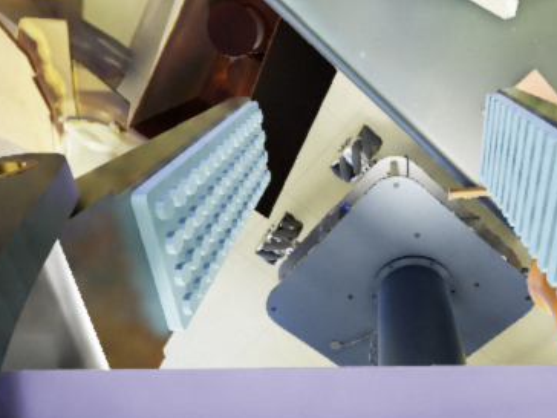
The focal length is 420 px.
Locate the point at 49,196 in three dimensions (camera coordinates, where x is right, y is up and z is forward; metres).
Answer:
(-0.019, 0.001, 0.041)

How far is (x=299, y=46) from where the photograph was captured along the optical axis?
0.723 metres

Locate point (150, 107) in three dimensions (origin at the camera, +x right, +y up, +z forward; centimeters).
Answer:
(-23.3, 19.4, 88.3)

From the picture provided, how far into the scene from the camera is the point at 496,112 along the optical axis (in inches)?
3.45

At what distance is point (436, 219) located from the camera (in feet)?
2.729

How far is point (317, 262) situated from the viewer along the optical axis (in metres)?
0.938

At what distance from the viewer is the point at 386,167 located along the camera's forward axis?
94.8cm

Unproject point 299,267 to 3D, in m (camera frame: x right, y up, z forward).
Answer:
(0.057, -0.132, 0.953)

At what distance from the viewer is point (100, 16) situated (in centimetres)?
110.4

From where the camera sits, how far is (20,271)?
0.106 feet

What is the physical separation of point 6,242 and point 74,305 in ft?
0.058

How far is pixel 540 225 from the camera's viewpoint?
2.55 inches

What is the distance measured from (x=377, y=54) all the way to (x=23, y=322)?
294 millimetres

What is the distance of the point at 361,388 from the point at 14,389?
19 mm

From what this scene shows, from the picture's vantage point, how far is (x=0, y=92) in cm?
87.5

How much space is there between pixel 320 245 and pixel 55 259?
0.885 m
